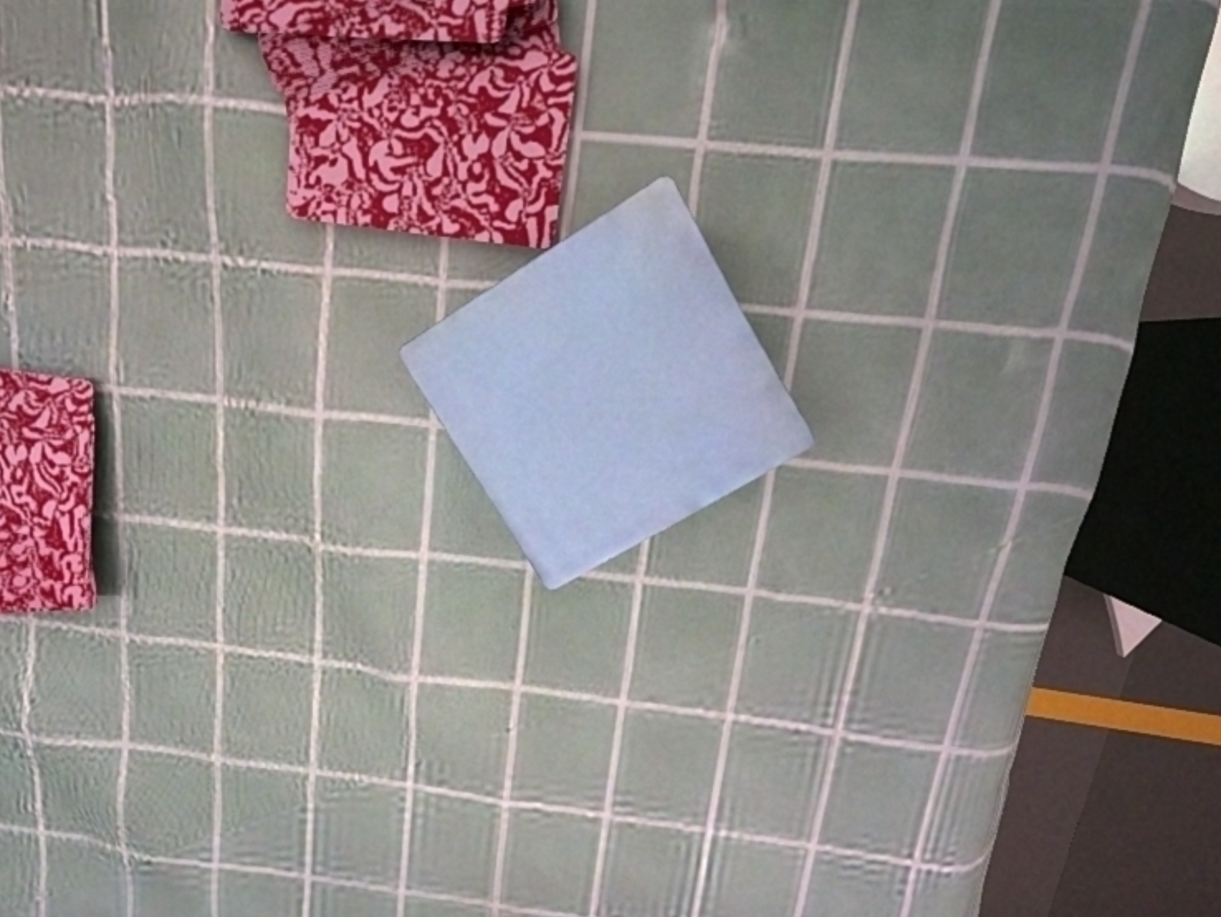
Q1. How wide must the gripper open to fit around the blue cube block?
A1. The width of the blue cube block is 7.0 centimeters.

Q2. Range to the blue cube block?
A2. The depth of the blue cube block is 14.1 centimeters.

